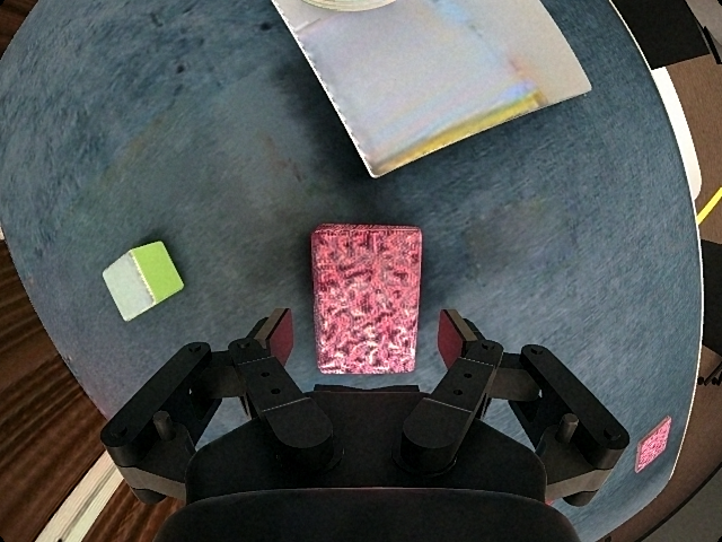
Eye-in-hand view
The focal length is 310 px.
point (667, 280) camera distance ... 18 centimeters
the white book located at (437, 68) depth value ... 13 centimeters
more distant of point (593, 513) / point (142, 286) ... point (593, 513)
Euclidean distance point (344, 294) to the white book located at (437, 68) ... 13 centimeters
